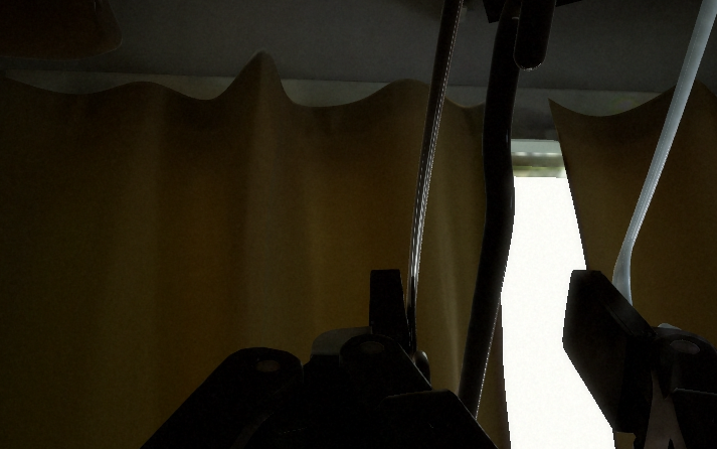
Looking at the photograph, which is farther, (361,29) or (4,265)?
(361,29)

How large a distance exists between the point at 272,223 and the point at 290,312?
16.4 centimetres

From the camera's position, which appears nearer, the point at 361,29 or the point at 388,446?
the point at 388,446

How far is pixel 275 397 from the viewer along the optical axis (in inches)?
4.38

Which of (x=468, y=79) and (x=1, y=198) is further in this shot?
(x=468, y=79)

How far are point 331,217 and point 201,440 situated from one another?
124.7 cm

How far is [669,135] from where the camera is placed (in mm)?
286

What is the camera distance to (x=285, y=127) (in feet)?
4.285

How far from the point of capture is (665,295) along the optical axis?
1295mm

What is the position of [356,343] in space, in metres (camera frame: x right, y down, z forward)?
(0.000, 0.022, 0.125)

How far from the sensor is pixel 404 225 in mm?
1229

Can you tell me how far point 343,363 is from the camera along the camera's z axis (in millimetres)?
121

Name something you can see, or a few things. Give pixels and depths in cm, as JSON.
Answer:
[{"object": "white coat hanger", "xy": [622, 275], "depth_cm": 38.5}, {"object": "black coat hanger", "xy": [524, 45], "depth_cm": 12.8}]

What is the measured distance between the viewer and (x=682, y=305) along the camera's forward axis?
1.268 metres

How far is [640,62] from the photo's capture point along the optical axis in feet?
5.709

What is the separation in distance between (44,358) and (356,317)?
52.1 cm

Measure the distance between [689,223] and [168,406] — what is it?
1.009 m

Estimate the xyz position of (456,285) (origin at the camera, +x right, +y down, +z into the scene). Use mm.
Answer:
(176, 109, 1236)
